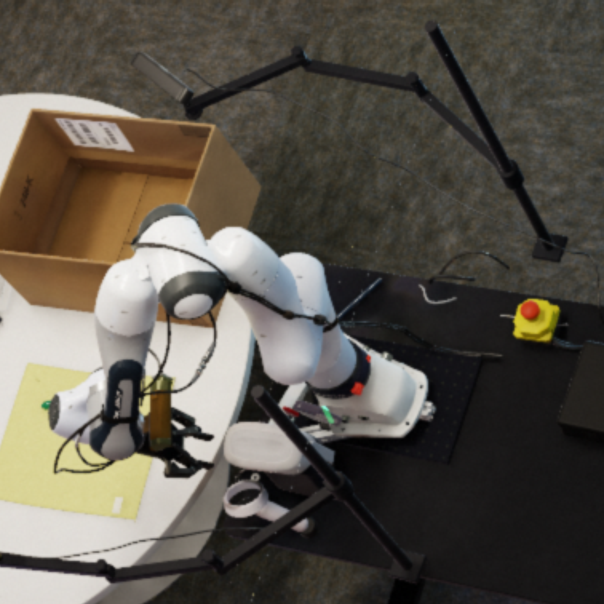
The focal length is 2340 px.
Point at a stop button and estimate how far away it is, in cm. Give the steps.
Pixel: (531, 326)
Edges: (514, 316), (559, 328)
Size in pixels = √((559 - 514)² + (328 - 316)²) = 47 px
Physical size ≈ 8.9 cm
Distance = focal length · physical size / size in pixels = 2340 · 8.9 / 47 = 443.1 cm
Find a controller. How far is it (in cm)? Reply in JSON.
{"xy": [246, 504], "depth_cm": 452.5}
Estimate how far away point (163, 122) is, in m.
4.904
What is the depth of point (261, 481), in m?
4.642
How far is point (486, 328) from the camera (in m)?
4.610
